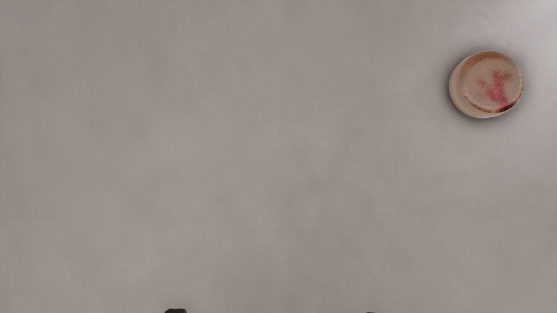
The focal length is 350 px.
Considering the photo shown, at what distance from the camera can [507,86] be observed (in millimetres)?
136

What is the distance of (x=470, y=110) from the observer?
13.8 centimetres

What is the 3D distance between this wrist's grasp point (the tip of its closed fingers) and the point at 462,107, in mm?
111

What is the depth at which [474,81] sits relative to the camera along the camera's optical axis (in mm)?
136

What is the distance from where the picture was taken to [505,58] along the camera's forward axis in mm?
137

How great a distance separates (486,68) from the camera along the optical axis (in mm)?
136

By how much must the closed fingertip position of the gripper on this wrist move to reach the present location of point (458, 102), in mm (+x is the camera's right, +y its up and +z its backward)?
(74, 67, -48)

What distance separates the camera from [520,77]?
0.446 ft

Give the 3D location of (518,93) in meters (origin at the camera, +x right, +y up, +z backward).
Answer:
(0.094, 0.025, -0.136)

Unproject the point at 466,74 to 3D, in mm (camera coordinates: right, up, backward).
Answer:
(74, 32, -136)

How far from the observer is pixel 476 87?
136 mm

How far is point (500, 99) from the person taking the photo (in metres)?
0.14

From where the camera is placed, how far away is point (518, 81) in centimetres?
13.6

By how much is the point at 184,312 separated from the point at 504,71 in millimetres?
143

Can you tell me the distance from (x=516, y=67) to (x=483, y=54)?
0.045ft

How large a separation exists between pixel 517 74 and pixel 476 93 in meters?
0.02

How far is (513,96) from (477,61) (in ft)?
0.06

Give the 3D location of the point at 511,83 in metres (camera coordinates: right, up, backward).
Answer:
(0.091, 0.029, -0.136)
